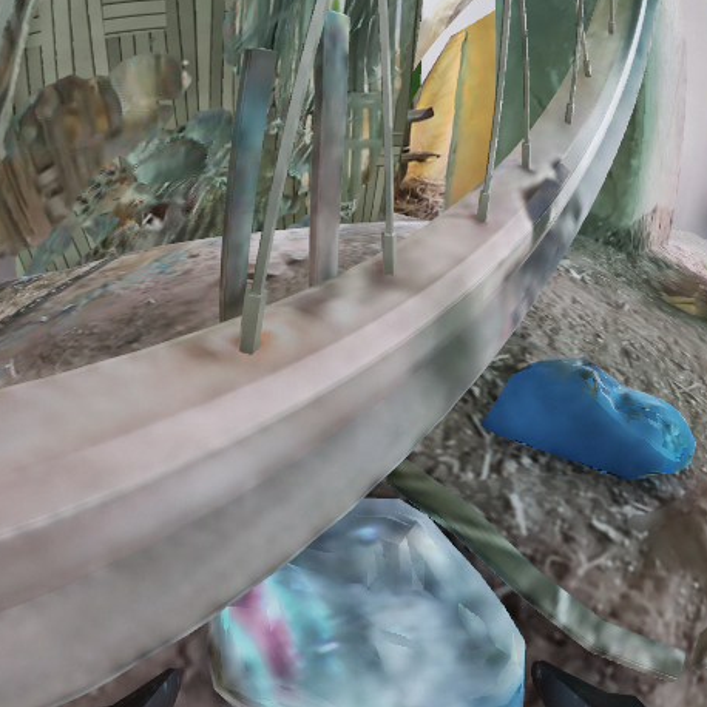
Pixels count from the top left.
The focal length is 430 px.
**Question:** Of the spot at pixel (588,462) and the spot at pixel (462,610), which is a longer way from the camera? Tell me briefly.
**Answer:** It's the spot at pixel (588,462).

**Question:** What's the distance to the crumpled blue wrapper at pixel (541,405) from the camera position? Tell me briefly.
**Answer:** It's roughly 173 mm from the lens.

**Question:** how far apart the crumpled blue wrapper at pixel (541,405) and the spot at pixel (102,477)
Tell me briefly.
**Answer:** ~171 mm

